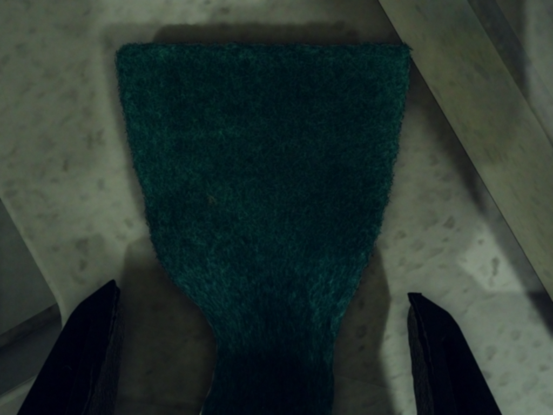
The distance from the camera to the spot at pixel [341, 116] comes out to 12.4 centimetres.
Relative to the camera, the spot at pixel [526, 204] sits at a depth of 13.0 centimetres.
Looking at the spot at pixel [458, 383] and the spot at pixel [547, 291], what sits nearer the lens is the spot at pixel [458, 383].
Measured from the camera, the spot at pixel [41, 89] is 14.9 centimetres away.
